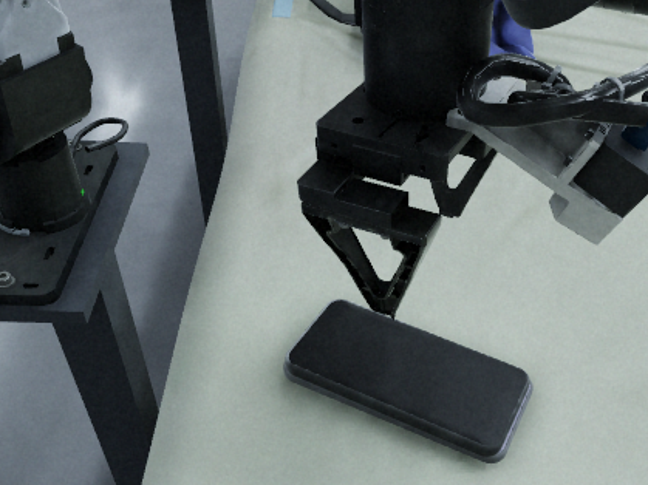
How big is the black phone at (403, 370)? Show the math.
True span ~ 15.6 cm
Edge pixels: (306, 328), (514, 418)
Span in the image = sqrt((514 - 306)**2 + (418 - 328)**2) = 227 px
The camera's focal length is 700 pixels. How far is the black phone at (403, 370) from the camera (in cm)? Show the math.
Depth = focal length * true span / span in the image = 700 * 15.6 / 227 = 48.1 cm
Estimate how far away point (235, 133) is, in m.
0.721
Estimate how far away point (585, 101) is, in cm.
27.9
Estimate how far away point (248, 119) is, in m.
0.726
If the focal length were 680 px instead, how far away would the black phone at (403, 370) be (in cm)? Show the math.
Depth = focal length * true span / span in the image = 680 * 15.6 / 227 = 46.7 cm
